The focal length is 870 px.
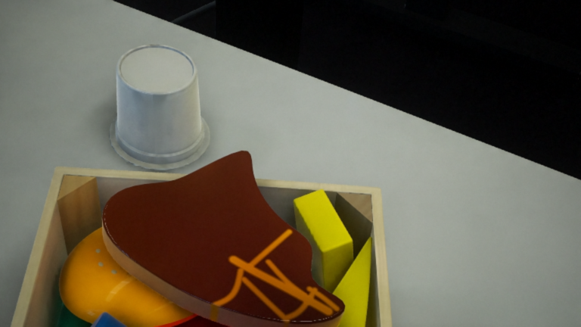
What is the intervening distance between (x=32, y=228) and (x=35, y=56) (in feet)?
0.414

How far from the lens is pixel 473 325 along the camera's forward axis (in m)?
0.383

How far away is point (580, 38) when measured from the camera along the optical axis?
180.9 centimetres

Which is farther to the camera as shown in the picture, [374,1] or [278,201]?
[374,1]

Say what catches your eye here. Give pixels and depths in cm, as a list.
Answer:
- small white cup (148,92): 40.5 cm
- toy steak (184,228): 31.4 cm

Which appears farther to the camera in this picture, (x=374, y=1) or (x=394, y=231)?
(x=374, y=1)

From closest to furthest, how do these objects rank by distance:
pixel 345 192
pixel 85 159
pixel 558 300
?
pixel 345 192, pixel 558 300, pixel 85 159

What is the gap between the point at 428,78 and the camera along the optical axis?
1.683m

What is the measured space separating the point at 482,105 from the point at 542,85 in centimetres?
14.4

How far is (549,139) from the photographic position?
1.585 metres

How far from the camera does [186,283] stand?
29.8 centimetres

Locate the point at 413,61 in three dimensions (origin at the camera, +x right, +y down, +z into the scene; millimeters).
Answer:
(241, -200, 1715)

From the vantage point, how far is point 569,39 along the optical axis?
1803 mm

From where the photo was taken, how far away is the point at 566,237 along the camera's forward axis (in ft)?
1.389

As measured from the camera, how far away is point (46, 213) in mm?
329

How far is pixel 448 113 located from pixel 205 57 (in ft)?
3.830

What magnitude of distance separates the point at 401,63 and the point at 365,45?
0.086 m

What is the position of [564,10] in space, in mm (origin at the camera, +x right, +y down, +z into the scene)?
(589, -329, 1876)
